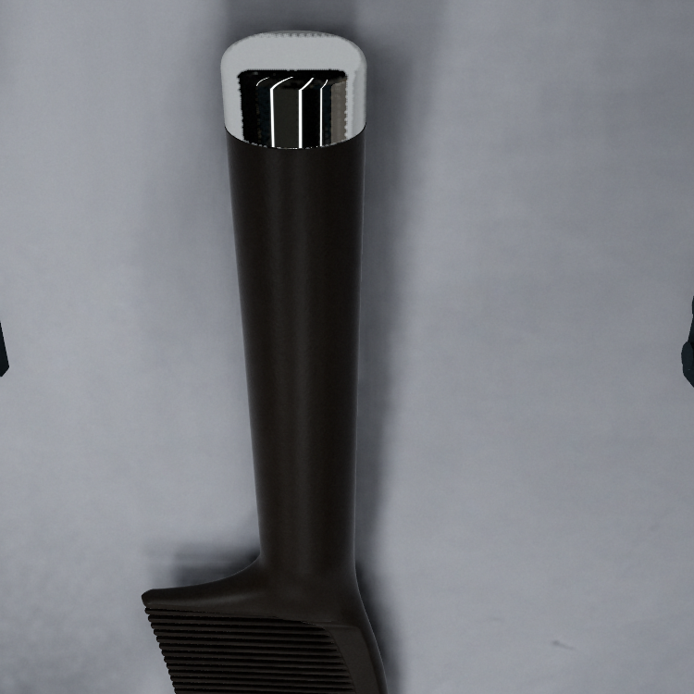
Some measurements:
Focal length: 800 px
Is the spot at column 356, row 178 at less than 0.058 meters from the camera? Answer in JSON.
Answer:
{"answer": false}
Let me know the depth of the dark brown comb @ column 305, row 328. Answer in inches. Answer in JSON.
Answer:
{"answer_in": 4.5}
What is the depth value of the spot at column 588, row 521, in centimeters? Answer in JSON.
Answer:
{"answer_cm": 16.7}
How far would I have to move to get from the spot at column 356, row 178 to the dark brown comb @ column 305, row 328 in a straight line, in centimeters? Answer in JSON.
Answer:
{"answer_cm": 2.3}
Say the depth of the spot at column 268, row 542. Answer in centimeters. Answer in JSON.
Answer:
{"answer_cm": 14.8}
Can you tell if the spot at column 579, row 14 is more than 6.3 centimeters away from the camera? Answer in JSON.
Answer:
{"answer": true}
